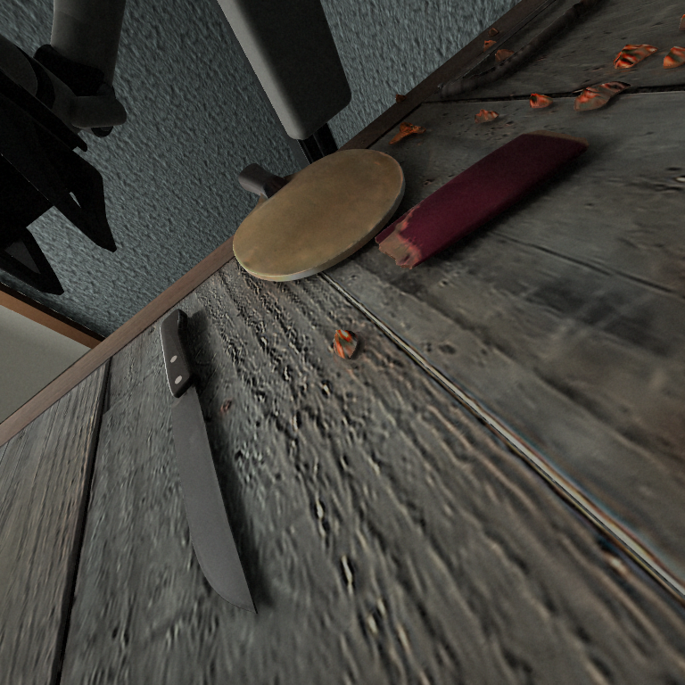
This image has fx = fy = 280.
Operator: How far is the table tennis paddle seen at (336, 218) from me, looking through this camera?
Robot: ~208 mm
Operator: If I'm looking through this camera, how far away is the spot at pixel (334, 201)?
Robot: ~223 mm
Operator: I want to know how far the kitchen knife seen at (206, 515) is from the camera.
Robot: ~123 mm
